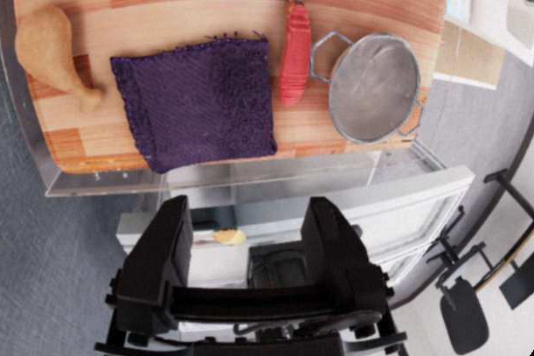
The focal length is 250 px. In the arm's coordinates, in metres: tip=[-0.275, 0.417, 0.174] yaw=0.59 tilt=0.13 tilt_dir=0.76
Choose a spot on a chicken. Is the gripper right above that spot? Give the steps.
Chicken: at (53, 66)
Spot straight below the gripper: (226, 120)
Error right in the picture ≈ -0.116 m
Error up in the picture ≈ 0.061 m
Picture right, in the arm's axes = (cos(yaw), sin(yaw)) = (cos(0.59), sin(0.59)) = (0.831, 0.556)
Picture up, in the arm's axes = (-sin(yaw), cos(yaw)) = (-0.556, 0.831)
Move = error right × picture right + error up × picture up = -0.116 × (0.831, 0.556) + 0.061 × (-0.556, 0.831) = (-0.130, -0.014) m
Goal = tip + move = (-0.275, 0.417) + (-0.130, -0.014) = (-0.405, 0.403) m
Distance to move = √((-0.130)² + (-0.014)²) = 0.131 m
Lined up (within 0.02 m)? 0.131 ≥ 0.02, so no
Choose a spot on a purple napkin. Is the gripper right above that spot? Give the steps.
Purple napkin: at (176, 108)
Spot straight below the gripper: (226, 120)
Error right in the picture ≈ -0.038 m
Error up in the picture ≈ 0.012 m
Picture right, in the arm's axes = (cos(yaw), sin(yaw)) = (cos(0.59), sin(0.59)) = (0.831, 0.556)
Picture up, in the arm's axes = (-sin(yaw), cos(yaw)) = (-0.556, 0.831)
Move = error right × picture right + error up × picture up = -0.038 × (0.831, 0.556) + 0.012 × (-0.556, 0.831) = (-0.038, -0.011) m
Goal = tip + move = (-0.275, 0.417) + (-0.038, -0.011) = (-0.313, 0.406) m
Distance to move = √((-0.038)² + (-0.011)²) = 0.040 m
Lined up (within 0.02 m)? 0.040 ≥ 0.02, so no
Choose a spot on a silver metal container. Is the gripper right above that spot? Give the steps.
Silver metal container: at (391, 75)
Spot straight below the gripper: (226, 120)
Error right in the picture ≈ 0.150 m
Error up in the picture ≈ 0.039 m
Picture right, in the arm's axes = (cos(yaw), sin(yaw)) = (cos(0.59), sin(0.59)) = (0.831, 0.556)
Picture up, in the arm's axes = (-sin(yaw), cos(yaw)) = (-0.556, 0.831)
Move = error right × picture right + error up × picture up = 0.150 × (0.831, 0.556) + 0.039 × (-0.556, 0.831) = (0.103, 0.116) m
Goal = tip + move = (-0.275, 0.417) + (0.103, 0.116) = (-0.172, 0.533) m
Distance to move = √(0.103² + 0.116²) = 0.155 m
Lined up (within 0.02 m)? 0.155 ≥ 0.02, so no
